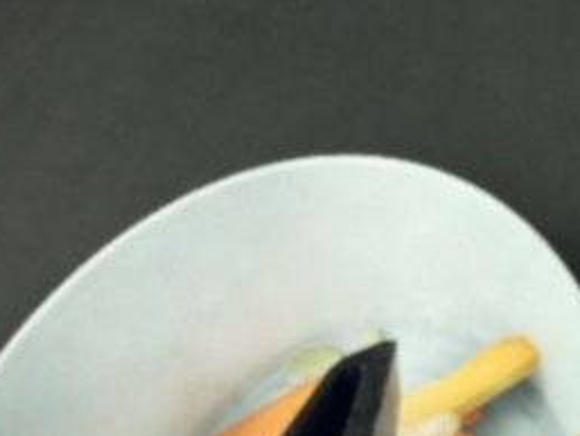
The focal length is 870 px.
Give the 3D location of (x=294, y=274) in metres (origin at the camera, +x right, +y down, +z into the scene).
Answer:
(0.002, 0.011, 0.185)

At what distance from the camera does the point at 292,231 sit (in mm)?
177

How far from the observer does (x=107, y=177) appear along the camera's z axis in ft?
0.870

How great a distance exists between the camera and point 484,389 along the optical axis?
160 mm

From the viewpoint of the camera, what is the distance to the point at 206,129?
257mm

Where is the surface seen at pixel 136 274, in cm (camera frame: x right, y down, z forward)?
(-2.7, 1.0, 18.0)

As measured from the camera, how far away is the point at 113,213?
256mm

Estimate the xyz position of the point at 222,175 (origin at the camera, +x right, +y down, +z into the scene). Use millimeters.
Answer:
(-16, -12, 244)

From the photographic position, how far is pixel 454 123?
21.5 centimetres

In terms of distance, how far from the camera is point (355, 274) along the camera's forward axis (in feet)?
0.596

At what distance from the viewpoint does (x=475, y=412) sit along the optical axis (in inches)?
6.56

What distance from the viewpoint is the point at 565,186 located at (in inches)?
7.49
